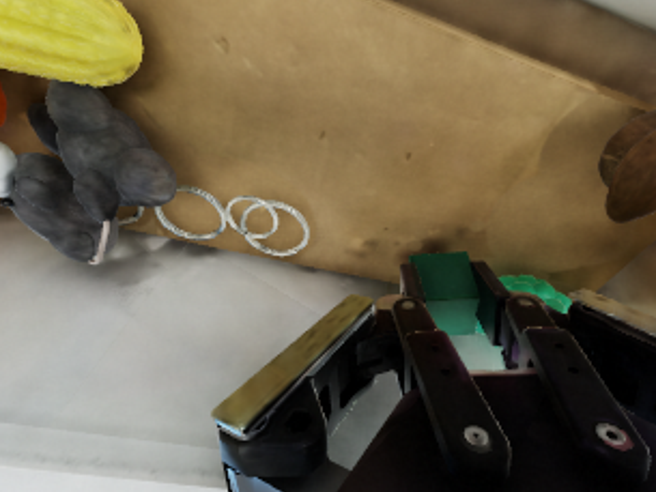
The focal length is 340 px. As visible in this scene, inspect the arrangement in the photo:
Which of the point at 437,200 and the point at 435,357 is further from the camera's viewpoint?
the point at 437,200

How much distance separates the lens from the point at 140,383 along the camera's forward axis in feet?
0.40

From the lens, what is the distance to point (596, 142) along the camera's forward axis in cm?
12.5

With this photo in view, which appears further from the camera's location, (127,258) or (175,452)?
(127,258)

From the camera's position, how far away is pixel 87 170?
0.416ft

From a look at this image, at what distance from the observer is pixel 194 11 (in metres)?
0.11

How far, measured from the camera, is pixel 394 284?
0.650 feet

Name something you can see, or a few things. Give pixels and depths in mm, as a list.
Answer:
- gray plush toy [82, 117]: 120 mm
- yellow long toy [7, 24]: 94 mm

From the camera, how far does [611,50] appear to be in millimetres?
110

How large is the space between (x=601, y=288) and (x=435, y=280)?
0.10m

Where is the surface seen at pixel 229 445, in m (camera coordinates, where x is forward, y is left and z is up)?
(0.077, 0.019, -0.041)

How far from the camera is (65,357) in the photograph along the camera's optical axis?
125 mm

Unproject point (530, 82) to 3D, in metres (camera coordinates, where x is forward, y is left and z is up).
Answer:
(0.110, -0.074, 0.059)

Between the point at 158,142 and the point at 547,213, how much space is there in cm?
17.8

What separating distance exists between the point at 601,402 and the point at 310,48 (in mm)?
127

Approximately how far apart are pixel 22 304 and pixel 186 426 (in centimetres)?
7.6

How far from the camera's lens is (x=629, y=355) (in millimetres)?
96

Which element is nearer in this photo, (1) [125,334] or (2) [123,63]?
(2) [123,63]
